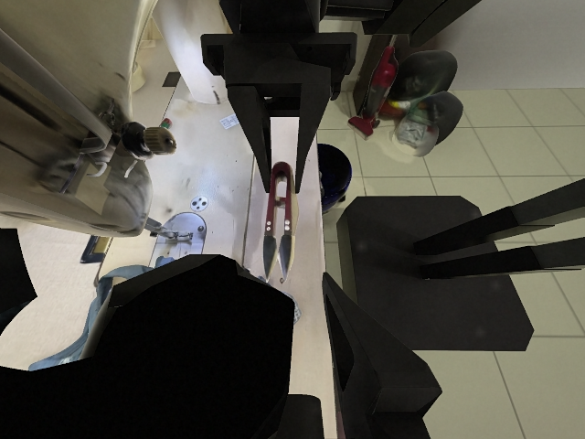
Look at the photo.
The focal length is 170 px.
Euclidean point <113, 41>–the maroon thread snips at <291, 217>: 0.17 m
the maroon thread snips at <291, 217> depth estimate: 0.15 m
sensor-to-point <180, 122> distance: 0.31 m
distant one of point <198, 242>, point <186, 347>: point <198, 242>
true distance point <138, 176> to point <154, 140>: 0.05 m
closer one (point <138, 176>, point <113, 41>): point <113, 41>
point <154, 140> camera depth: 0.12 m
